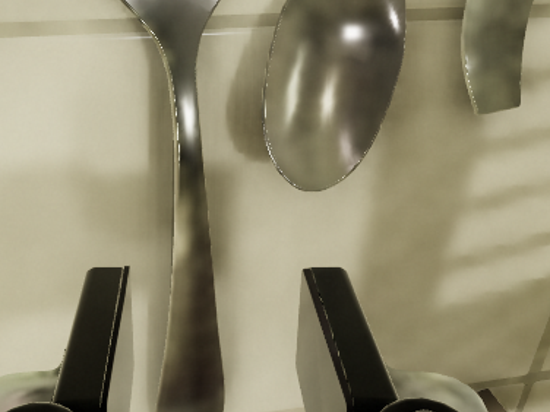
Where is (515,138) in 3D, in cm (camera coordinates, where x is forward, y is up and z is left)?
(18.8, 1.6, -5.6)

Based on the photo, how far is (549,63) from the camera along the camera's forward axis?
0.18 m

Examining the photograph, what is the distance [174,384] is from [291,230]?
0.153 feet

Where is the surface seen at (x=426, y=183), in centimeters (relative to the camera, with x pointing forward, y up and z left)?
(18.6, 0.5, -3.5)

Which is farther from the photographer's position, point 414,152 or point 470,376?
point 470,376

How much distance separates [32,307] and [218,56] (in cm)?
7.0

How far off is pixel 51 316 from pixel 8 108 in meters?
0.05

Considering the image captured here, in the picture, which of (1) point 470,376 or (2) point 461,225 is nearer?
(2) point 461,225

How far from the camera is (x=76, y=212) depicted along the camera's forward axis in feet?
0.52

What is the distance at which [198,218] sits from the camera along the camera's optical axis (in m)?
0.15

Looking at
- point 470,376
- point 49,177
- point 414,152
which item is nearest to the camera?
point 49,177

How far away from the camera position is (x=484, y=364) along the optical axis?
0.743ft

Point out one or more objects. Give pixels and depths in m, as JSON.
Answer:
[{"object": "spoon", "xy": [341, 29], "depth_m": 0.158}]

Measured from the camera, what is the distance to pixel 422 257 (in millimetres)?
198

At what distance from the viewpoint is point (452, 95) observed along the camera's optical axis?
17.6 cm

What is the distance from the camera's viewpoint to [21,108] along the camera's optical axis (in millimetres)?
145

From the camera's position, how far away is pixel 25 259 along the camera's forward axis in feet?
0.53

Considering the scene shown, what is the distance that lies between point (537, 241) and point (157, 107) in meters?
0.11
